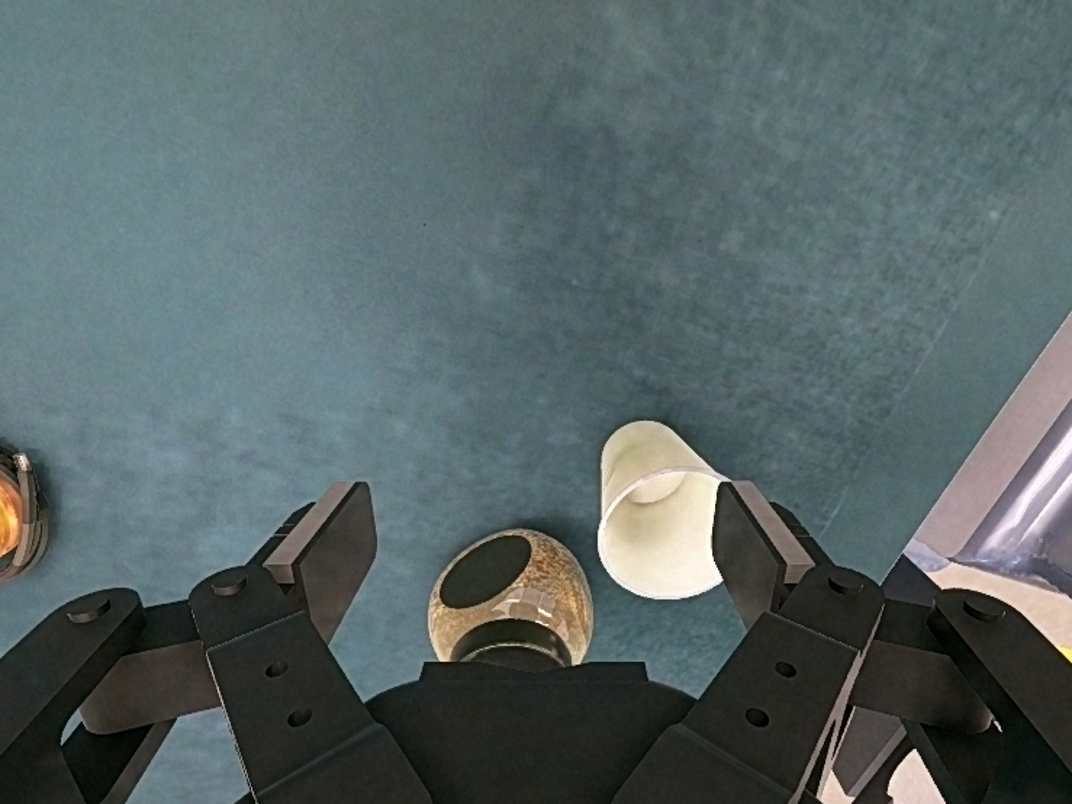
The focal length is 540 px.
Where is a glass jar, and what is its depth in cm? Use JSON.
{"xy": [506, 560], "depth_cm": 30.2}
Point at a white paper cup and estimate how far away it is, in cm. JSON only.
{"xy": [668, 479], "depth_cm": 32.9}
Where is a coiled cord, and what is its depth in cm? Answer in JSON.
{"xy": [34, 537], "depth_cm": 32.0}
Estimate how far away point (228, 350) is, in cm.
29.2
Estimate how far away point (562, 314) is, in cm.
29.2
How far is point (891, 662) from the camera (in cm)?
8.4
